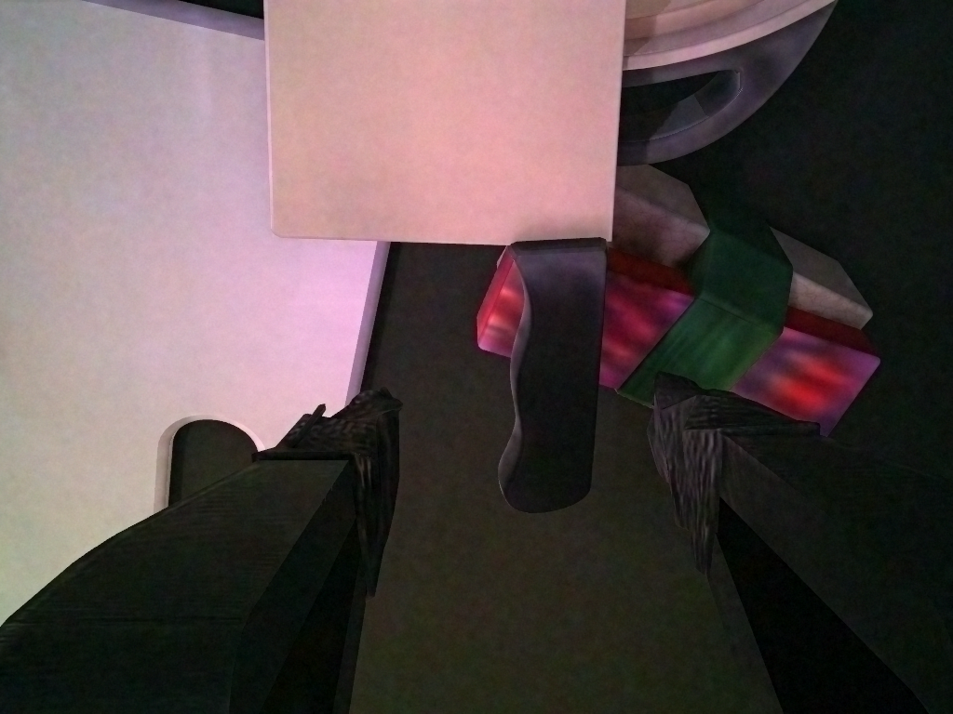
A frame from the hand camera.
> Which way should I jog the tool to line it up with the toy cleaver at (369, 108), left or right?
My answer: left.
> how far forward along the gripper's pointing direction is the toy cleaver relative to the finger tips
11 mm or so.
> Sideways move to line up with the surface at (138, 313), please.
From here, 82 mm left.
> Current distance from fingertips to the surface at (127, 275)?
It's 107 mm.
